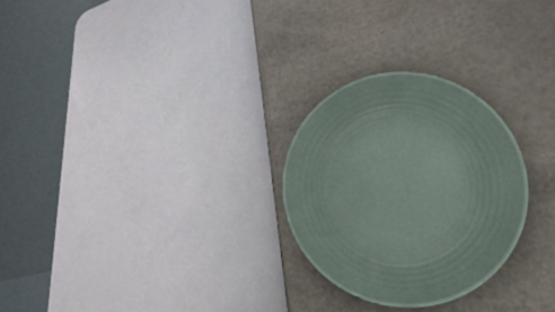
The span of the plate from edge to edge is 19 centimeters.
